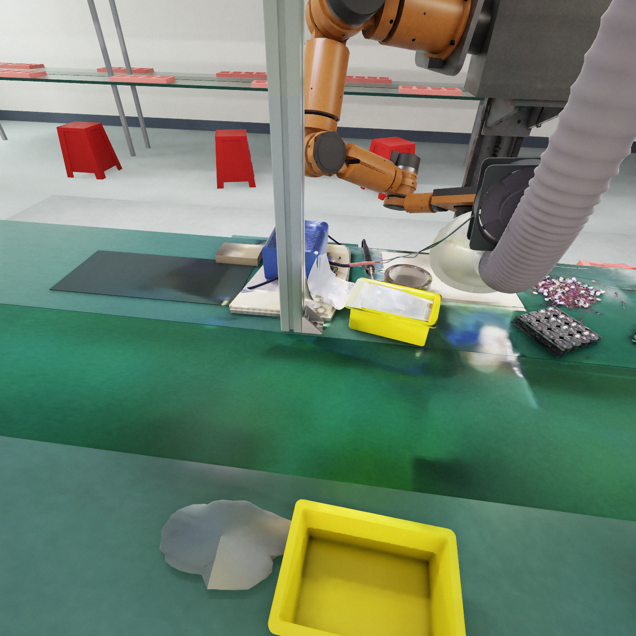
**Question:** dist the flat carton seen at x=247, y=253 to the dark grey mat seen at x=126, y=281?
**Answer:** 271mm

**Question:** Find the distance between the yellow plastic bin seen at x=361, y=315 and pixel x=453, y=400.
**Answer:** 210mm

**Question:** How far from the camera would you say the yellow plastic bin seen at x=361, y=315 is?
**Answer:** 664mm

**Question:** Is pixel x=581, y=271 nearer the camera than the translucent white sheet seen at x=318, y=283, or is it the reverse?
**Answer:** the translucent white sheet seen at x=318, y=283

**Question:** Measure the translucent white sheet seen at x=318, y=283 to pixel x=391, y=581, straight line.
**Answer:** 504mm

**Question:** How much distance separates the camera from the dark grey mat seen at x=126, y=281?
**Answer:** 796mm

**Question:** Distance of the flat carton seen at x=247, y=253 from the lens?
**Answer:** 866mm

